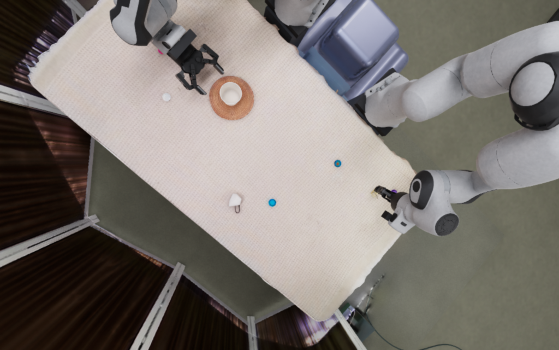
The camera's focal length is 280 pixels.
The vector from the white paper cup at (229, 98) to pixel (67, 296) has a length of 897 millimeters.
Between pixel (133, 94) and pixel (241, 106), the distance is 368 millimeters.
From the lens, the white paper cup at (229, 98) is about 1014 millimeters away.
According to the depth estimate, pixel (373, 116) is 1062 millimeters from the camera.
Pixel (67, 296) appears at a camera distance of 993 millimeters.
